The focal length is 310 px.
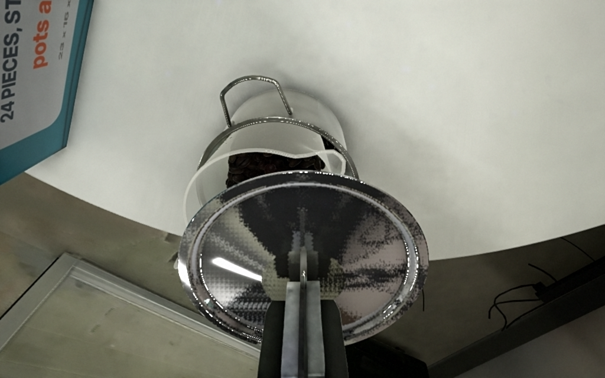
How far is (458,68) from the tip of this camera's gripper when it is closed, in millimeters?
181

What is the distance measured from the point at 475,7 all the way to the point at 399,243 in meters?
0.163

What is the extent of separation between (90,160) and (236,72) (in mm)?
144

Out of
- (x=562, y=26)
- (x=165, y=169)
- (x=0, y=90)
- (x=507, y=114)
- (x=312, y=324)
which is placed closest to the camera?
(x=312, y=324)

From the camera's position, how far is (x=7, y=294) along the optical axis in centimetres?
146.3

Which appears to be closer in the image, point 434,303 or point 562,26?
point 562,26

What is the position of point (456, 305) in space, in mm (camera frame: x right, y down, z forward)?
(724, 547, 1449)

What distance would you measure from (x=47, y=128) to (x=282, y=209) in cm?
19.9

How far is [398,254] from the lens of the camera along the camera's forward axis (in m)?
0.121

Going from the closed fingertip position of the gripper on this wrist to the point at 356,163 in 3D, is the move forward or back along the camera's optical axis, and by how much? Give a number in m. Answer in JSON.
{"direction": "forward", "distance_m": 0.124}

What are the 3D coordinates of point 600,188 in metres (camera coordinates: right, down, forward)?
(0.244, -0.001, 0.253)

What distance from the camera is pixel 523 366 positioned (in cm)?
138.8

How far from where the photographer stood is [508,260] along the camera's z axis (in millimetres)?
1291

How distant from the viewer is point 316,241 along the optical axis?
4.49 inches

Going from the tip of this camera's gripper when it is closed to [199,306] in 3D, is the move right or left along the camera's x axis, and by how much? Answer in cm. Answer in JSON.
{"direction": "left", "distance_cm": 4.4}

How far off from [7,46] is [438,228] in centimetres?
31.3

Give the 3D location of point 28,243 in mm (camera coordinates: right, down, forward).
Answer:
(-1139, 225, 1286)

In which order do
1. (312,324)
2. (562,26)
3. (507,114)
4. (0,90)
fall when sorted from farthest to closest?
(507,114)
(562,26)
(0,90)
(312,324)

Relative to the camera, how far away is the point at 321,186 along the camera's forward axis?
0.346ft

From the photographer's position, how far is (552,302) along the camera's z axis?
1.420 metres

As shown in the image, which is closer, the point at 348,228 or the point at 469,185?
the point at 348,228

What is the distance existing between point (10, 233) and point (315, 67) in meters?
1.613

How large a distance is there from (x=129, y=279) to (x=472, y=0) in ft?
5.200

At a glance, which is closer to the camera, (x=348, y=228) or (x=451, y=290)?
(x=348, y=228)

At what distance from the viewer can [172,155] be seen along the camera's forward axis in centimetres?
24.6

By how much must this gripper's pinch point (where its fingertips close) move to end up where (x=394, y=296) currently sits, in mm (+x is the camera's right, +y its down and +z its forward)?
(40, 5, 13)

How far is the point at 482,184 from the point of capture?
9.99 inches
